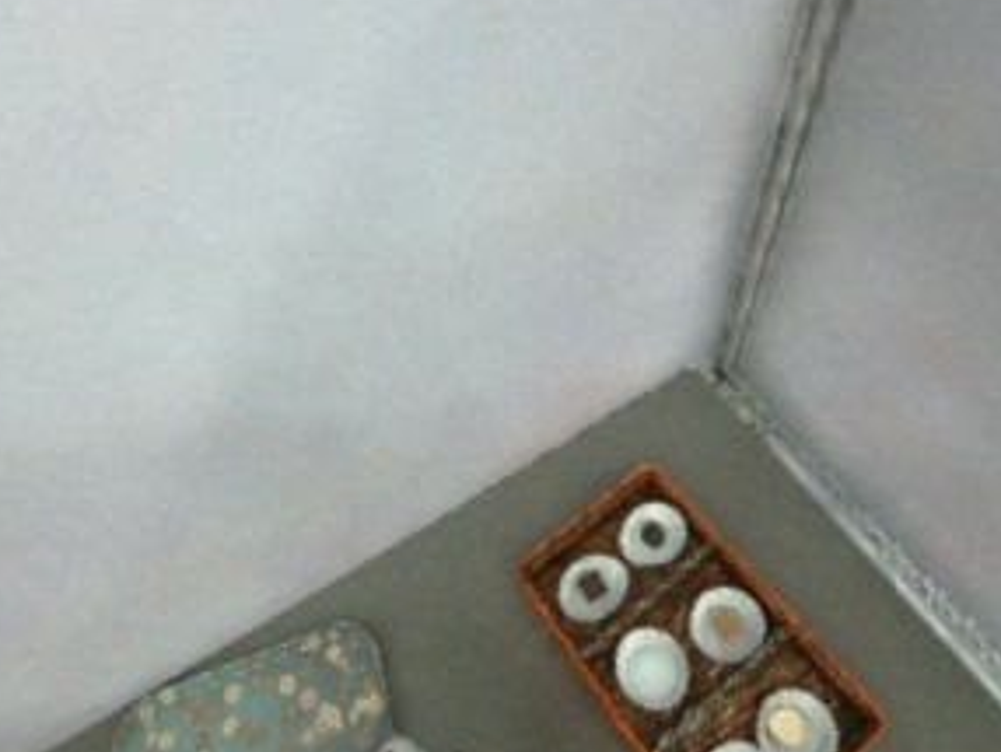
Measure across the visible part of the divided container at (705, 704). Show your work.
Actual size ≈ 19.4 cm
Edges: (626, 726), (766, 598)
Apparent size = sqrt((766 - 626)^2 + (726 - 598)^2) = 190 px
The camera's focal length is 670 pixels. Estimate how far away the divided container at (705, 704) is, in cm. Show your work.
Distance from the camera = focal length * actual size / apparent size = 670 * 19.4 / 190 = 68.4 cm
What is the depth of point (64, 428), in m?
0.44
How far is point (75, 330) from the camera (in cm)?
39.7
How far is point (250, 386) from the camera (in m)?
0.51
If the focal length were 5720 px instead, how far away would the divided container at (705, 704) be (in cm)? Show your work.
Distance from the camera = focal length * actual size / apparent size = 5720 * 19.4 / 190 = 584.0 cm
